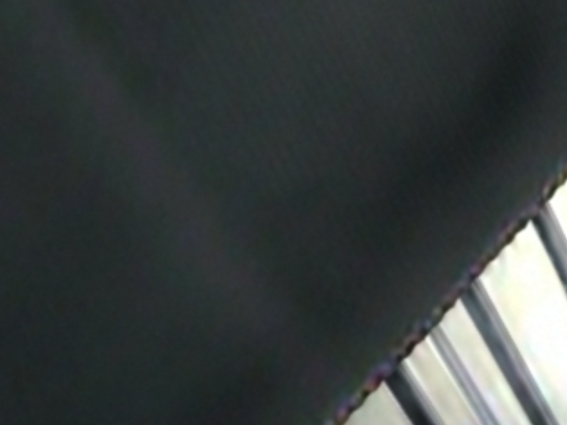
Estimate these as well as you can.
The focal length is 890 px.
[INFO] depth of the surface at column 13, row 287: 9.0 in
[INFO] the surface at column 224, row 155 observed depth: 10.0 in
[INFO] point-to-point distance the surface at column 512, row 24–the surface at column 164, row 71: 5.0 in
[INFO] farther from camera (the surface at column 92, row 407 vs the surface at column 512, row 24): the surface at column 512, row 24
